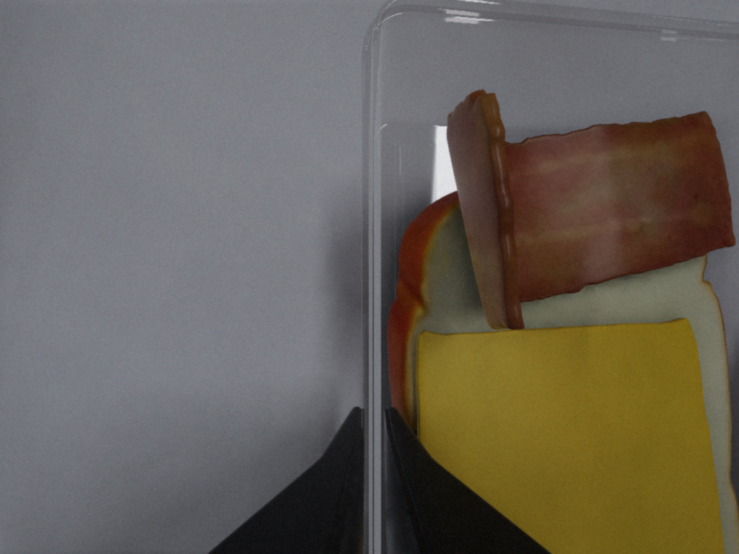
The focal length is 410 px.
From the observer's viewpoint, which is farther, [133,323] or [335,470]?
[133,323]

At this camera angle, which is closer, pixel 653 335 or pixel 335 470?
pixel 335 470

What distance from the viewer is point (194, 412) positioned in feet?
0.412

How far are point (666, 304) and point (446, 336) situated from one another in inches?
2.78

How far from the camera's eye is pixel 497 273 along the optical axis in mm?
69

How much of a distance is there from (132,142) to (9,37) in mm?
45

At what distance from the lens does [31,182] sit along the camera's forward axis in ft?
0.394

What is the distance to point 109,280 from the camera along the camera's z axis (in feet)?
0.402

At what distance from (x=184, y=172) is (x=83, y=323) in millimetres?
55

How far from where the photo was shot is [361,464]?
79 millimetres

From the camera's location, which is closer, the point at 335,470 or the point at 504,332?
the point at 335,470

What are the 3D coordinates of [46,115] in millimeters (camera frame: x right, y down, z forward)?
(-96, -48, 121)

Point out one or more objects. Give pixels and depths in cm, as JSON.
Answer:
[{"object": "brown bacon strip", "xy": [623, 208], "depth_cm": 11.5}]

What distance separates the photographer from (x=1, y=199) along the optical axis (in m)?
0.119

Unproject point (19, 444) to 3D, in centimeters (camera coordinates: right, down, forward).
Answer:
(-10.2, 4.9, 11.9)

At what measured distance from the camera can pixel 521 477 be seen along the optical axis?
0.107 meters

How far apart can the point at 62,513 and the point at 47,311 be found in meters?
0.060

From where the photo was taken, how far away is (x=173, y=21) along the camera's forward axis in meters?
0.126
